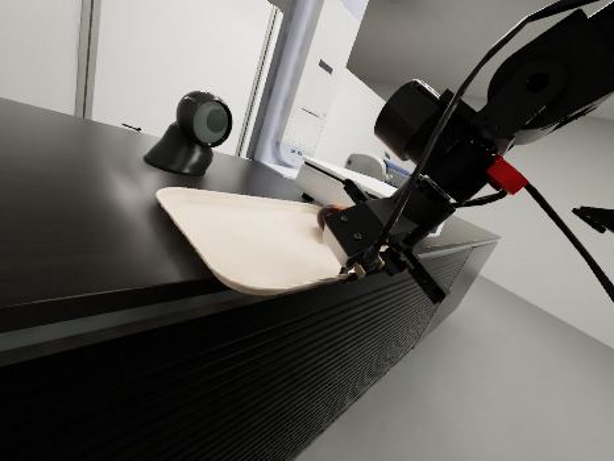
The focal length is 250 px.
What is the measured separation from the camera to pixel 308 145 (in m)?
0.974

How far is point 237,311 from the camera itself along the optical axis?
296 mm

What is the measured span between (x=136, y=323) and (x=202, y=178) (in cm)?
35.2

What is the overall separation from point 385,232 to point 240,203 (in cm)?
32.2

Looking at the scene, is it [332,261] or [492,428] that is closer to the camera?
[332,261]

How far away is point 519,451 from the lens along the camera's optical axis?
46.56 inches

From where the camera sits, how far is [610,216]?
17.31 inches

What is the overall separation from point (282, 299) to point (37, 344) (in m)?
0.208

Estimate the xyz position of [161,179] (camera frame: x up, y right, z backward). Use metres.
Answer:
(0.083, -0.226, -0.450)

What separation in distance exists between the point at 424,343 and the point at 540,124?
203.5cm

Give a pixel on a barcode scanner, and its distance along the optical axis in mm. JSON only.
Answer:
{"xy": [196, 142], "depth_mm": 502}

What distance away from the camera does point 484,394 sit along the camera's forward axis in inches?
58.49

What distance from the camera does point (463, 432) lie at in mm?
1199

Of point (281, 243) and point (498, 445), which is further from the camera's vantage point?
point (498, 445)

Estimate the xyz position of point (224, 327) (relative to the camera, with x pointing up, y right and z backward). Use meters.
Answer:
(-0.107, -0.084, -0.295)

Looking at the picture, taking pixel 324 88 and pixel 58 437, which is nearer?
pixel 58 437

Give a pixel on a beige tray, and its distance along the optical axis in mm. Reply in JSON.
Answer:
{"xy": [235, 239], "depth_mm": 330}

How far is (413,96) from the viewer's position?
0.705ft

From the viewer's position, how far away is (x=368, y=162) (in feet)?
3.359
